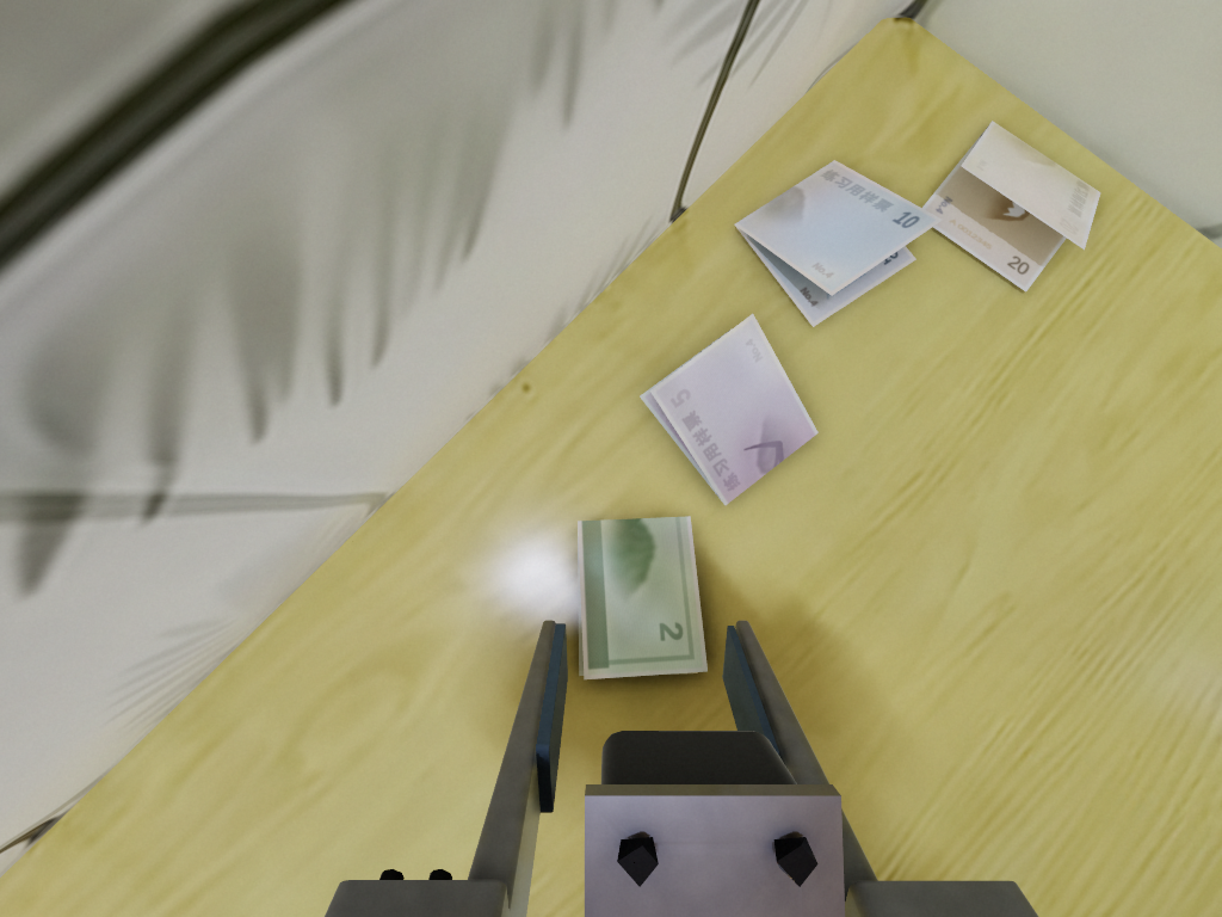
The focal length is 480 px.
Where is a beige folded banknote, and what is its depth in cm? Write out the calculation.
Location: (1001, 222)
Opposite edges: (955, 167), (1063, 242)
Apparent size = √((1063 − 955)² + (242 − 167)²) = 131 px
Physical size ≈ 6.6 cm
Distance from the camera = focal length × physical size ÷ apparent size = 480 × 6.6 ÷ 131 = 24.2 cm
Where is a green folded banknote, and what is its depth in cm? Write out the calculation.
Location: (631, 573)
Opposite edges: (636, 518), (643, 675)
Apparent size = √((643 − 636)² + (675 − 518)²) = 157 px
Physical size ≈ 6.8 cm
Distance from the camera = focal length × physical size ÷ apparent size = 480 × 6.8 ÷ 157 = 20.8 cm
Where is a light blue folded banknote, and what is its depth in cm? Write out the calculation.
Location: (828, 214)
Opposite edges: (808, 176), (878, 284)
Apparent size = √((878 − 808)² + (284 − 176)²) = 129 px
Physical size ≈ 6.8 cm
Distance from the camera = focal length × physical size ÷ apparent size = 480 × 6.8 ÷ 129 = 25.3 cm
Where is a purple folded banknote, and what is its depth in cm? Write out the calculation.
Location: (744, 400)
Opposite edges: (682, 451), (786, 374)
Apparent size = √((786 − 682)² + (451 − 374)²) = 129 px
Physical size ≈ 5.9 cm
Distance from the camera = focal length × physical size ÷ apparent size = 480 × 5.9 ÷ 129 = 22.0 cm
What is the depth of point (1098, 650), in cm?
22.1
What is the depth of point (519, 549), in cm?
22.9
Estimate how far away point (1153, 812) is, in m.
0.210
